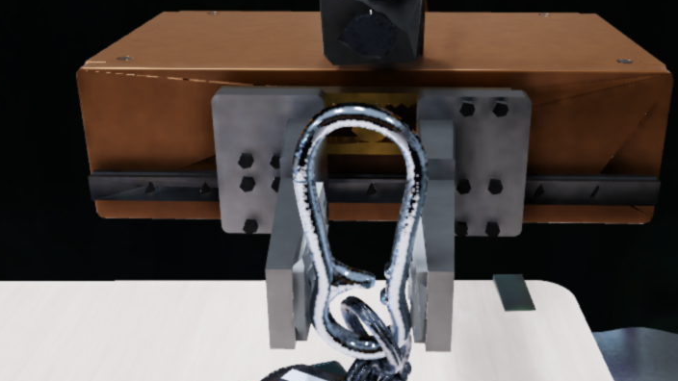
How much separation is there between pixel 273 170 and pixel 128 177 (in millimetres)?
42

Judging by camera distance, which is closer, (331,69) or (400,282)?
(400,282)

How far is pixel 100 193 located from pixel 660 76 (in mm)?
151

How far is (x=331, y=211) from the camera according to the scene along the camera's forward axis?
212 millimetres

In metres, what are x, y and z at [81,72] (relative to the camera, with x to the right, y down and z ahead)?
(-0.067, -0.031, 0.201)

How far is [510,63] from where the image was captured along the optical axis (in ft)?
0.65

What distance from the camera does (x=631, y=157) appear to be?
0.659 ft

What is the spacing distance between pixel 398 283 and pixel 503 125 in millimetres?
70

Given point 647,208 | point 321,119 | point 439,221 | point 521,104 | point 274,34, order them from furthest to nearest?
point 274,34 > point 647,208 > point 521,104 > point 439,221 > point 321,119

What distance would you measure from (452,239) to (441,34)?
0.11m

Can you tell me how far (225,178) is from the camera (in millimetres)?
195

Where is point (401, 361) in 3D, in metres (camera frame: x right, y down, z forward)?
(0.011, 0.030, 0.134)

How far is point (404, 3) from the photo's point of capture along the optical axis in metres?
0.17

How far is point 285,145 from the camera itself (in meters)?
0.17

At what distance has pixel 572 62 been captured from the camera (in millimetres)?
200

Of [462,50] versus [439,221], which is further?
[462,50]

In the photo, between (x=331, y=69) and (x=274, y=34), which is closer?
(x=331, y=69)

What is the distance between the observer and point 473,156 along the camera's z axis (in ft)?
0.62

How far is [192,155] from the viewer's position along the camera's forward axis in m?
0.21

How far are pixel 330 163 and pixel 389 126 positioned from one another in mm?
89

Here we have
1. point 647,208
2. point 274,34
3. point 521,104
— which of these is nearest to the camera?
point 521,104

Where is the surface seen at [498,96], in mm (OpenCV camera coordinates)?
(39, -23, 181)
